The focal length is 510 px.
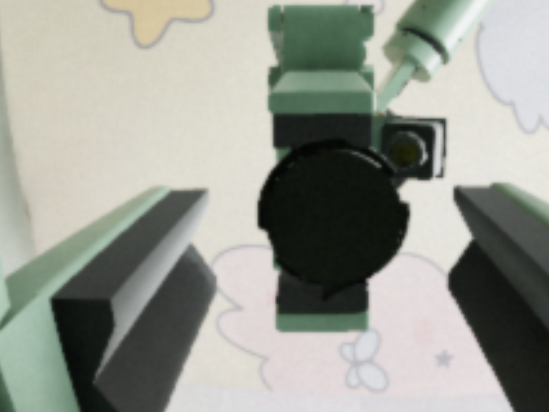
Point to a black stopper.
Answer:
[333, 194]

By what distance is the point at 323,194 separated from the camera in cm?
10.9

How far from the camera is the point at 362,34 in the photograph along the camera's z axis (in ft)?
0.50

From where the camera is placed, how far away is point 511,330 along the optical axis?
6.6cm

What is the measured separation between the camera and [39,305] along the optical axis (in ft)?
0.16

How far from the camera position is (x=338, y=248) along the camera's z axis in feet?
0.37

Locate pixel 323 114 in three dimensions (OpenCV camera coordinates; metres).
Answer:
(0.010, -0.019, 0.106)

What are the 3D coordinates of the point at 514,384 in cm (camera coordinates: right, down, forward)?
(3.2, 2.4, 5.9)

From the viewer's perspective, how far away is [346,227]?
0.11m

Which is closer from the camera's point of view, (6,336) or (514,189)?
(6,336)

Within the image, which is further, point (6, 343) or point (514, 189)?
point (514, 189)

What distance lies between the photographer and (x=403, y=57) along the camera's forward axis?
427mm

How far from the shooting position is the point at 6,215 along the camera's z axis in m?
0.53

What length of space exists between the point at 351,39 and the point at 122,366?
0.12 metres

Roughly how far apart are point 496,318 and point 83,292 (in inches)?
2.33

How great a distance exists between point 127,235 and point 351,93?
2.22 inches
